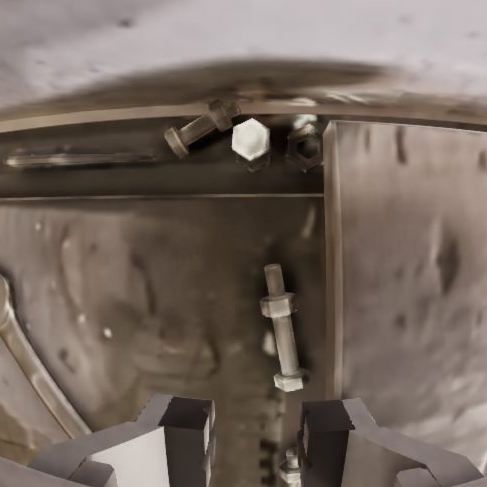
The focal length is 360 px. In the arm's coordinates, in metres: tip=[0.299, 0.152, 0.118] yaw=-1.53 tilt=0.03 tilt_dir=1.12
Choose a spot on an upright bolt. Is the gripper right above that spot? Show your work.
Upright bolt: pixel (247, 145)
Spot straight below the gripper: (260, 363)
Gap right in the image ≈ -0.006 m
Gap up in the image ≈ 0.078 m
Image right, in the arm's axes = (cos(yaw), sin(yaw)) = (cos(-1.53), sin(-1.53)) = (0.041, -0.999)
Image up, in the arm's axes = (-sin(yaw), cos(yaw)) = (0.999, 0.041)
Move = gap right × image right + gap up × image up = -0.006 × (0.041, -0.999) + 0.078 × (0.999, 0.041) = (0.078, 0.009) m
Goal = tip + move = (0.299, 0.152) + (0.078, 0.009) = (0.377, 0.161) m
Length of the move = √(0.078² + 0.009²) = 0.079 m
Lined up (within 0.02 m)? 0.079 ≥ 0.02, so no
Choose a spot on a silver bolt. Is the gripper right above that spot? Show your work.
Silver bolt: pixel (276, 306)
Spot straight below the gripper: (260, 363)
Gap right in the image ≈ 0.005 m
Gap up in the image ≈ 0.024 m
Image right, in the arm's axes = (cos(yaw), sin(yaw)) = (cos(-1.53), sin(-1.53)) = (0.041, -0.999)
Image up, in the arm's axes = (-sin(yaw), cos(yaw)) = (0.999, 0.041)
Move = gap right × image right + gap up × image up = 0.005 × (0.041, -0.999) + 0.024 × (0.999, 0.041) = (0.024, -0.004) m
Goal = tip + move = (0.299, 0.152) + (0.024, -0.004) = (0.323, 0.148) m
Length of the move = √(0.024² + (-0.004)²) = 0.024 m
Lined up (within 0.02 m)? 0.024 ≥ 0.02, so no
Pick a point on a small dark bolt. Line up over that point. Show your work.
Small dark bolt: pixel (222, 121)
Spot straight below the gripper: (260, 363)
Gap right in the image ≈ -0.017 m
Gap up in the image ≈ 0.093 m
Image right, in the arm's axes = (cos(yaw), sin(yaw)) = (cos(-1.53), sin(-1.53)) = (0.041, -0.999)
Image up, in the arm's axes = (-sin(yaw), cos(yaw)) = (0.999, 0.041)
Move = gap right × image right + gap up × image up = -0.017 × (0.041, -0.999) + 0.093 × (0.999, 0.041) = (0.092, 0.021) m
Goal = tip + move = (0.299, 0.152) + (0.092, 0.021) = (0.391, 0.173) m
Length of the move = √(0.092² + 0.021²) = 0.094 m
Lined up before the move (within 0.02 m)? 0.094 ≥ 0.02, so no
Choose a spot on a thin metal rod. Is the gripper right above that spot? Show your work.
Thin metal rod: pixel (49, 160)
Spot straight below the gripper: (260, 363)
Gap right in the image ≈ -0.102 m
Gap up in the image ≈ 0.078 m
Image right, in the arm's axes = (cos(yaw), sin(yaw)) = (cos(-1.53), sin(-1.53)) = (0.041, -0.999)
Image up, in the arm's axes = (-sin(yaw), cos(yaw)) = (0.999, 0.041)
Move = gap right × image right + gap up × image up = -0.102 × (0.041, -0.999) + 0.078 × (0.999, 0.041) = (0.074, 0.105) m
Goal = tip + move = (0.299, 0.152) + (0.074, 0.105) = (0.373, 0.257) m
Length of the move = √(0.074² + 0.105²) = 0.128 m
Lined up (within 0.02 m)? 0.128 ≥ 0.02, so no
